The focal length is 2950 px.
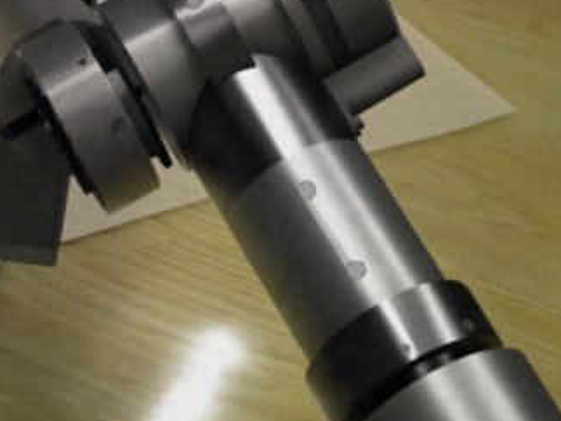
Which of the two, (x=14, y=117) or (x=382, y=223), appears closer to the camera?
(x=382, y=223)

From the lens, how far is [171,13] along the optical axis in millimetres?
844

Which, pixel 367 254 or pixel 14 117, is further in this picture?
pixel 14 117

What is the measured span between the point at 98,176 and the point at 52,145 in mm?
62

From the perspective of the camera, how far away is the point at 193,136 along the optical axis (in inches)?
33.25

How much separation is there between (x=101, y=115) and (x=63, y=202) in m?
0.181

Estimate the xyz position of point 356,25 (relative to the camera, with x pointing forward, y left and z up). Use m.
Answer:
(0.849, -0.022, 0.053)

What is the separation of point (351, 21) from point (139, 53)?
0.062 metres

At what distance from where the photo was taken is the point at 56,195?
1015 mm

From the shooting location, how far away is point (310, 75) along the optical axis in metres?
0.849

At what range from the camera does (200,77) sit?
2.760ft

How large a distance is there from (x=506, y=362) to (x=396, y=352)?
30 mm

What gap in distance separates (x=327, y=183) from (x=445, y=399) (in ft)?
0.248

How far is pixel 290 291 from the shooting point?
821mm

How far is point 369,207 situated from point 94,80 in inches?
3.43

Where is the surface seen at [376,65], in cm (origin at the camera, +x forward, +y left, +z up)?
(85.5, -2.8, 4.2)

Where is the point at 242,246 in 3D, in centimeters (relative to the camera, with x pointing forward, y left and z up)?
(83.9, 1.1, -1.0)

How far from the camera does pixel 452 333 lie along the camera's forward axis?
0.800 metres

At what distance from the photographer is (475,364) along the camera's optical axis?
792 mm

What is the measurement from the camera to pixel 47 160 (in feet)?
2.958
